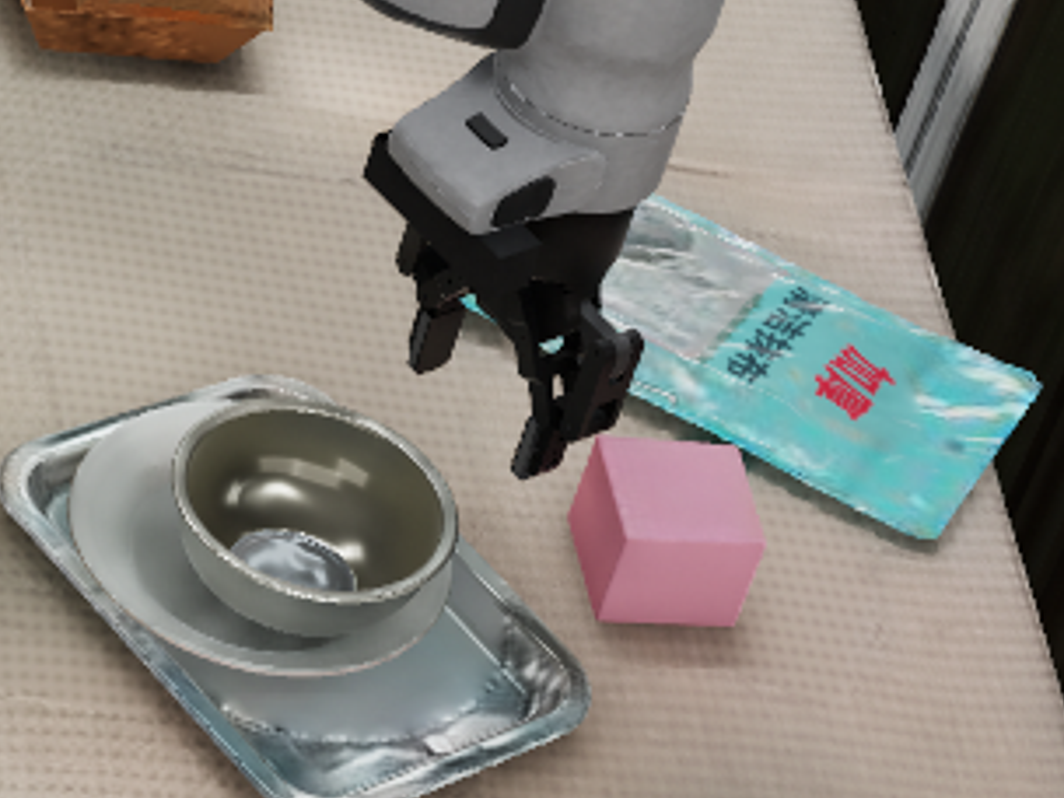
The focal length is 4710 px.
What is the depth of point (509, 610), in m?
2.206
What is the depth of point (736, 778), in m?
2.181
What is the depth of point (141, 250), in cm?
237.9
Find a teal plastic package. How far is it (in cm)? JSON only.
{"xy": [803, 404], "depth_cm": 236.3}
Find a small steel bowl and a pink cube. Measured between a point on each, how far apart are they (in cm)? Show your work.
Small steel bowl: at (292, 512), depth: about 223.7 cm
Pink cube: at (645, 561), depth: about 221.8 cm
Difference in the image plane: about 16.7 cm
Depth difference = 223.7 - 221.8 = 1.9 cm
Distance = sqrt(difference in the image plane^2 + depth difference^2) = sqrt(16.7^2 + 1.9^2) = 16.8 cm
